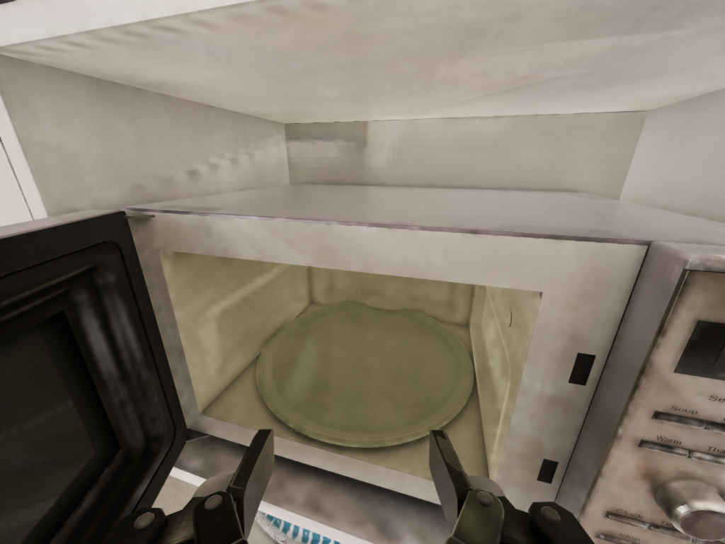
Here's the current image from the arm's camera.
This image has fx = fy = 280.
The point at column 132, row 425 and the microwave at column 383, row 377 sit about ten inches from each other.
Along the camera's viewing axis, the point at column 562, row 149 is sixteen inches out.
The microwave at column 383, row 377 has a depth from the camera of fifteen inches.
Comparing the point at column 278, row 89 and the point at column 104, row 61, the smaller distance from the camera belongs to the point at column 104, row 61.
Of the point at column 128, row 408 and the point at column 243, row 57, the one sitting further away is the point at column 128, row 408.
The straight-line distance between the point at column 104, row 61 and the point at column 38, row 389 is nine inches.
